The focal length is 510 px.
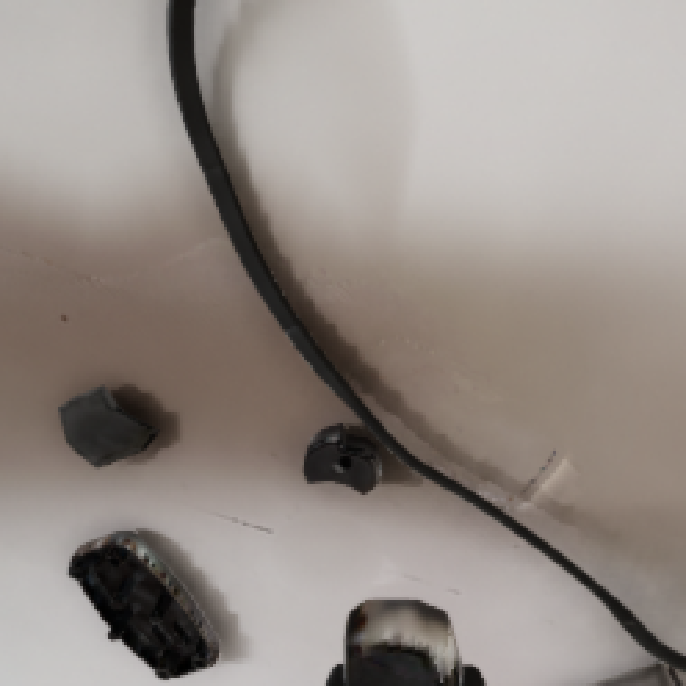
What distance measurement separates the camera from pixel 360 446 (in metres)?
0.125

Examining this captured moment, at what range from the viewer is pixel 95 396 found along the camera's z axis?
0.127m

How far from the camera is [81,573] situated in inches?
6.01

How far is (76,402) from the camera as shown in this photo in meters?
0.129

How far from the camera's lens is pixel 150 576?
157 mm

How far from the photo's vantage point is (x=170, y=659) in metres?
0.168

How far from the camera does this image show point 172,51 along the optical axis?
0.278ft

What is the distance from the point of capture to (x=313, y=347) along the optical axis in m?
0.113
